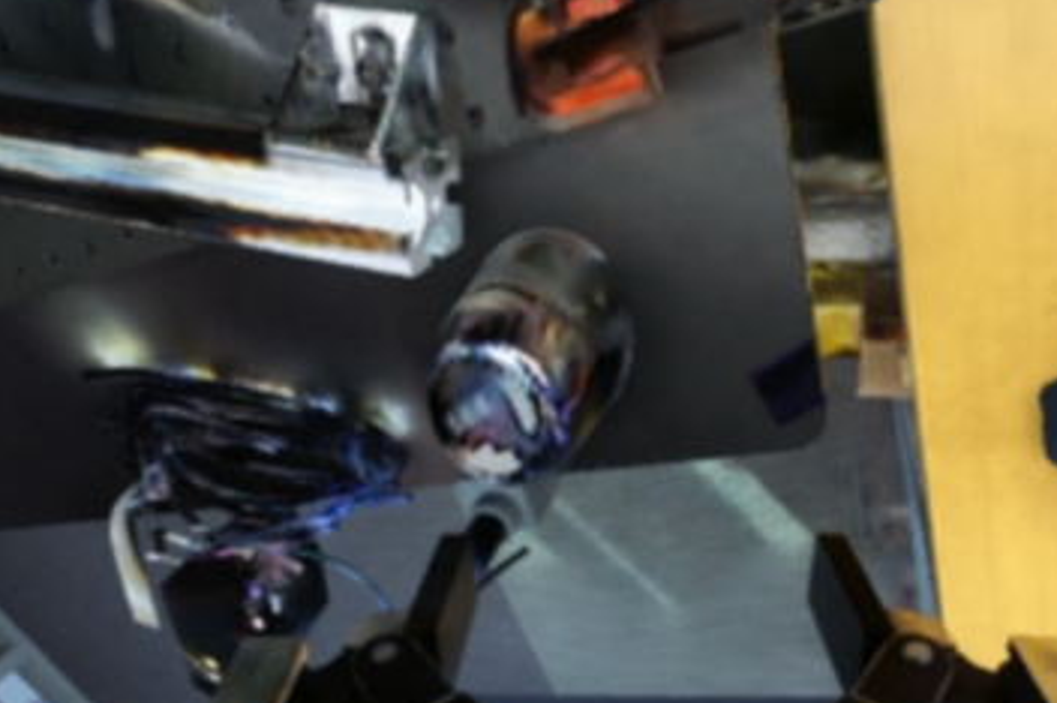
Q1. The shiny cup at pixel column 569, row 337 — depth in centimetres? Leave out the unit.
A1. 22.8

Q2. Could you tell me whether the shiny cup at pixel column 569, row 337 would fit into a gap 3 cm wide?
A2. no

